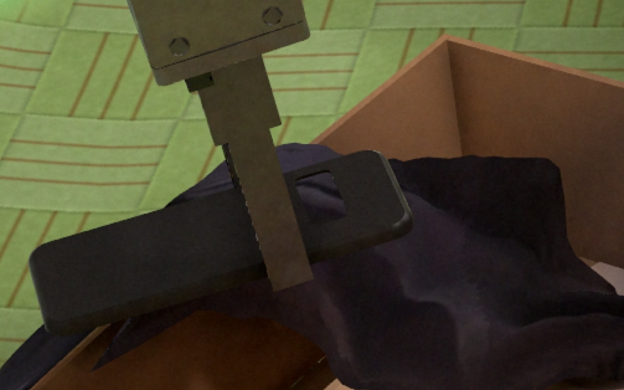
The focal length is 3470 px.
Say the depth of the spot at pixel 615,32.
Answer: 50.8 inches
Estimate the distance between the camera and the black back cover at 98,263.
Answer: 40.7 inches
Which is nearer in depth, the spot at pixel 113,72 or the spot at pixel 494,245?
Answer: the spot at pixel 494,245
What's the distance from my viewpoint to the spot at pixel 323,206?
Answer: 43.6 inches
